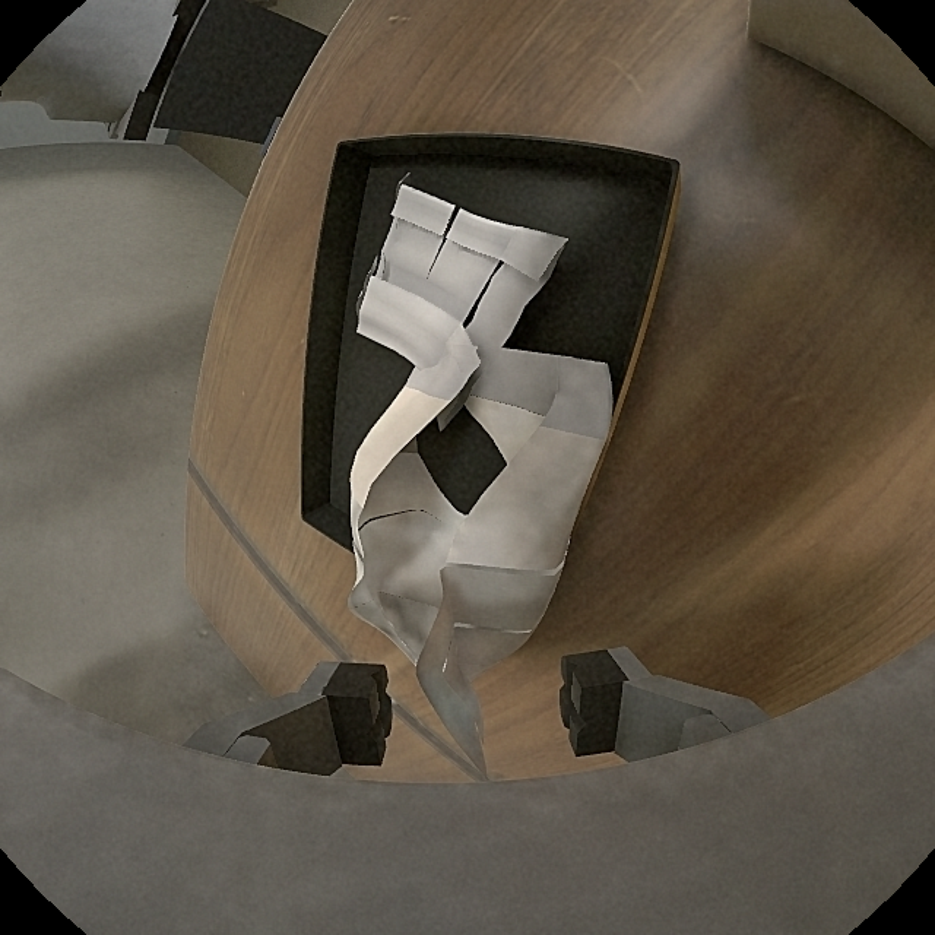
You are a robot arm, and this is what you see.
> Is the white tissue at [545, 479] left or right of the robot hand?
right
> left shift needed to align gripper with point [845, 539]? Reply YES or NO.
NO
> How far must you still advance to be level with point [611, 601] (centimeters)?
5.6cm
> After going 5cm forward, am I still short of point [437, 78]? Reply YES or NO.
NO
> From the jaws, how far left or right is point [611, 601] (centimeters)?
right: 5.2cm
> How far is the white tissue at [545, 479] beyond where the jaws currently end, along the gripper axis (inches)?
0.2in
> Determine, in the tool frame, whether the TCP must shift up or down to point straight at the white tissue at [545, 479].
up
